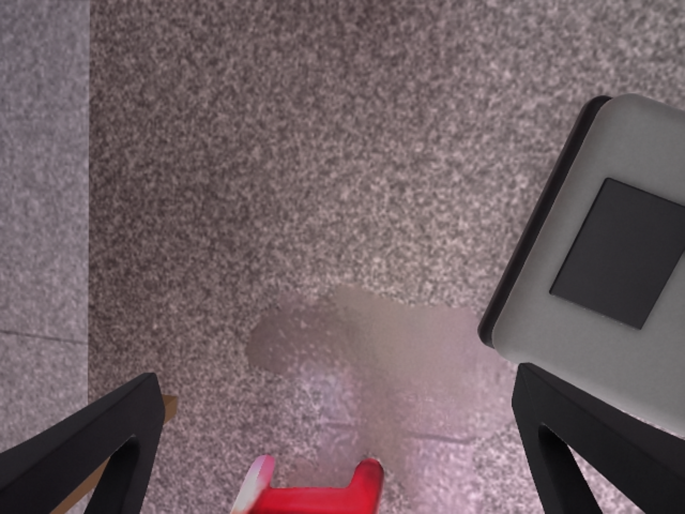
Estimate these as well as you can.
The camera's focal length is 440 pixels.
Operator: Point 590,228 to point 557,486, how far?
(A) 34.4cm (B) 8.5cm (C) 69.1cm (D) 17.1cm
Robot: C
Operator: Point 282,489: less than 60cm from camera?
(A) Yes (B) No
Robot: B
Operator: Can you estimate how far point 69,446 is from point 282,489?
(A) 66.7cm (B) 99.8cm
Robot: B
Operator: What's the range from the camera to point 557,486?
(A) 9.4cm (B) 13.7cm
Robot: A
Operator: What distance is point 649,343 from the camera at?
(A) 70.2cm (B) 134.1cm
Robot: A
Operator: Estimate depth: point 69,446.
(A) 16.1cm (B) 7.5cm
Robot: B
